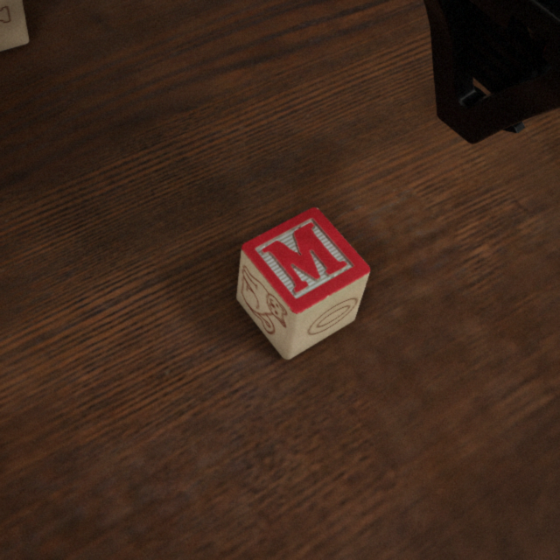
Query: Could you figure out which of the point at (351, 450) and the point at (383, 197) is farther away? Return JSON.
Result: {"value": "point at (383, 197)"}
Query: Could you figure out which of the point at (38, 423) and the point at (66, 177) is farther away? Return JSON.
Result: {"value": "point at (66, 177)"}
Query: Could you figure out which of the point at (227, 262) and the point at (134, 458) is farther away? Return JSON.
Result: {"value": "point at (227, 262)"}
Query: How far apart, point to point, are the point at (66, 177) and the point at (348, 469) in cm? Return JSON.
Result: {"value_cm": 14.5}
Query: how far away is the point at (348, 469) from the camera in this shot
(Unit: cm) Return JSON.
Result: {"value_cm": 27.7}
